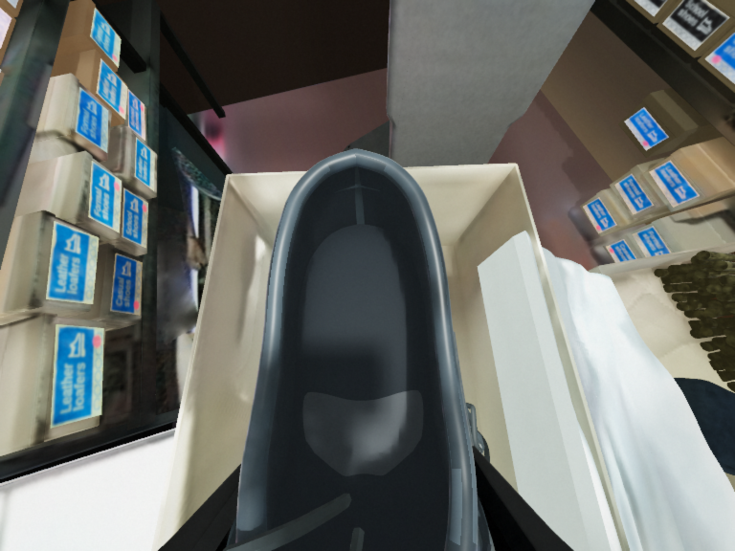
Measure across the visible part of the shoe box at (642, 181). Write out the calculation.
Physical size ≈ 17.8 cm
Edge pixels: (637, 164), (651, 213)
Apparent size = √((651 − 637)² + (213 − 164)²) = 51 px
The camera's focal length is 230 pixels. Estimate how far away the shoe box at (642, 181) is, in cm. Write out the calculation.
Depth = focal length × physical size / apparent size = 230 × 17.8 / 51 = 80.3 cm
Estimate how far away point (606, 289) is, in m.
0.155
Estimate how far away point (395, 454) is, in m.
0.102
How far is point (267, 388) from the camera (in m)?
0.068
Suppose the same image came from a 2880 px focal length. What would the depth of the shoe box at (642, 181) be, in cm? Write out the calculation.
Depth = focal length × physical size / apparent size = 2880 × 17.8 / 51 = 1005.2 cm
